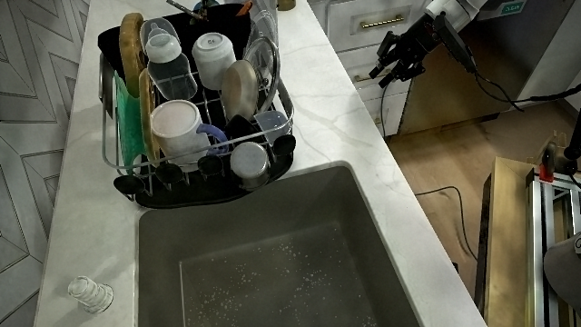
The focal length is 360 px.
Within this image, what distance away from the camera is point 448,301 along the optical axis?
534 mm

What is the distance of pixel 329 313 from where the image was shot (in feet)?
2.477

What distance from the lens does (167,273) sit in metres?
0.743

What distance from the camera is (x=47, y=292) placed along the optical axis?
57.3 centimetres

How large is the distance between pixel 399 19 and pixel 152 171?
3.239 ft

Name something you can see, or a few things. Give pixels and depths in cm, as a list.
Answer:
- silver cup (246, 173): 53.6 cm
- glass pot lid (268, 57): 63.6 cm
- baby bottle (182, 84): 70.4 cm

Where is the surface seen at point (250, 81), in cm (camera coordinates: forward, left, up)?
(63.9, 7.1, 14.5)

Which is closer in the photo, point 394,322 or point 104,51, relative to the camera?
point 394,322

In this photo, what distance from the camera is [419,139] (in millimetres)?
1930

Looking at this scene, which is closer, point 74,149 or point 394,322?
point 394,322

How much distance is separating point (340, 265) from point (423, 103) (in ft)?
3.639

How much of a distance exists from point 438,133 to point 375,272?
146.1cm

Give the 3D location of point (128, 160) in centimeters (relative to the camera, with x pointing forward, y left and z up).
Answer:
(56.7, 25.3, 0.5)

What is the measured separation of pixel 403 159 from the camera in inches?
73.02

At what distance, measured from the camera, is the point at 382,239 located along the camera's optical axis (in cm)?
60.8

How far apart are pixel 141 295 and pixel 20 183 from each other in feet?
0.876

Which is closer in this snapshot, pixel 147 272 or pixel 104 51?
pixel 147 272

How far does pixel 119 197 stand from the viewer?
67.6 centimetres
